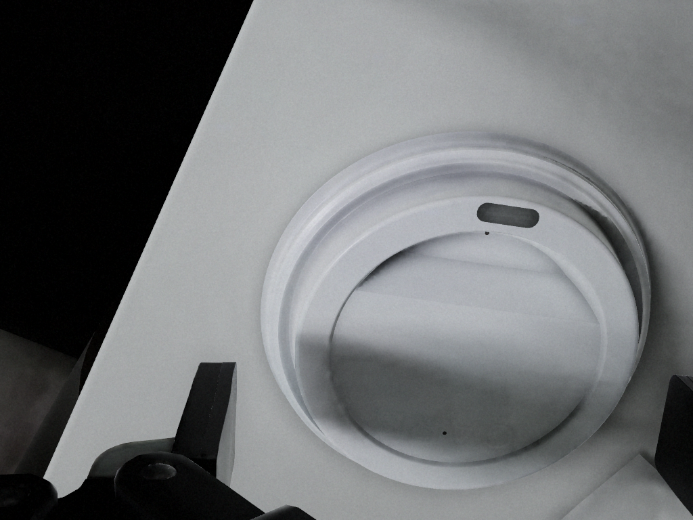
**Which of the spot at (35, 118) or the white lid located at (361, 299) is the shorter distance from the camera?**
The white lid located at (361, 299)

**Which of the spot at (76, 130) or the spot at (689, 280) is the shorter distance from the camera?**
The spot at (689, 280)

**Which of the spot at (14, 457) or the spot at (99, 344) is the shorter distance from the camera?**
The spot at (99, 344)

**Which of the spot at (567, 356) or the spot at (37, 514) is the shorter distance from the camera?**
The spot at (37, 514)

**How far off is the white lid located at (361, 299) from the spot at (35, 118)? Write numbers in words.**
Ninety-seven centimetres

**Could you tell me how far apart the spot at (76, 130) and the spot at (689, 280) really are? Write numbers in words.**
Ninety-seven centimetres

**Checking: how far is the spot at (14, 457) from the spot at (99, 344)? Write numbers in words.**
One hundred six centimetres

